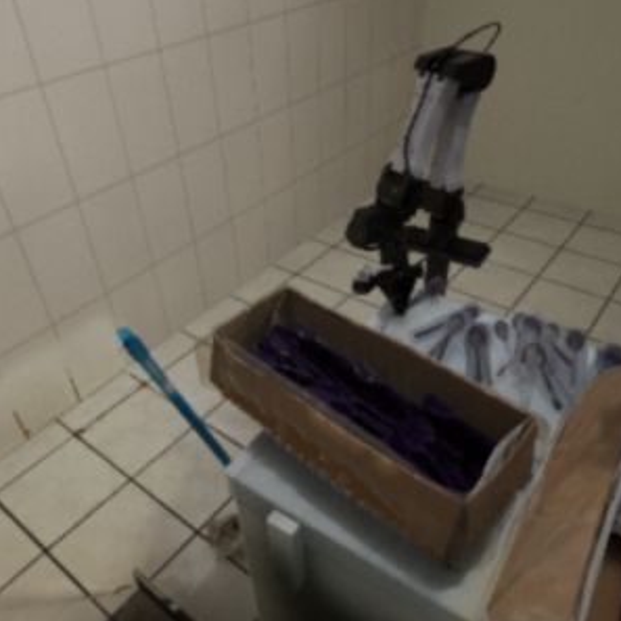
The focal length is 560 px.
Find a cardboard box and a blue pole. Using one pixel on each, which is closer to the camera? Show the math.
Cardboard box: at (479, 517), depth ≈ 65.3 cm
Blue pole: at (155, 375), depth ≈ 88.5 cm
Compare the depths: 65.3 < 88.5
Closer to the camera: cardboard box
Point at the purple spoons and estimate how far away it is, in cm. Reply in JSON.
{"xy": [458, 444], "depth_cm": 86.8}
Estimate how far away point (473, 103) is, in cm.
107.6
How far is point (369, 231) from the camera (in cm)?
106.3
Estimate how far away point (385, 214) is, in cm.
107.9
